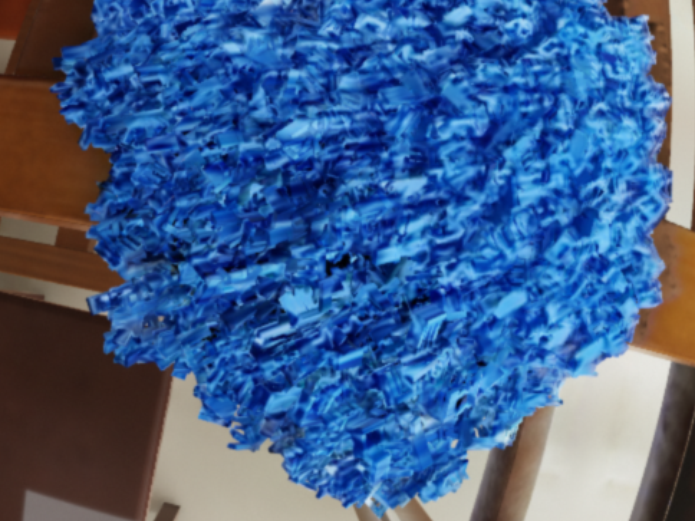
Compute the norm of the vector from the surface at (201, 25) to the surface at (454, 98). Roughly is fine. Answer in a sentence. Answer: The actual distance between the surface at (201, 25) and the surface at (454, 98) is close to 0.08 m.
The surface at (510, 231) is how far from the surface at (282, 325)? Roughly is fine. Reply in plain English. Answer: Straight-line distance, the surface at (282, 325) to the surface at (510, 231): 0.07 m.
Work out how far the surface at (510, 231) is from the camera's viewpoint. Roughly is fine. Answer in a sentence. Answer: The surface at (510, 231) lies at roughly 0.15 m from the camera.
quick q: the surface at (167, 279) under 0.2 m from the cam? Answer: yep
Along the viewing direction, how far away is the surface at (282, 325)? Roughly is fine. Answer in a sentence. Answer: The distance from the camera to the surface at (282, 325) comes out to 0.15 m.
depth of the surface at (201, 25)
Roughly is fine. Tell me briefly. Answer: The surface at (201, 25) sits 0.15 m from the camera.
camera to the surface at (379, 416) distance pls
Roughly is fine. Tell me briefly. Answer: The scene depth at the surface at (379, 416) is 0.15 m.
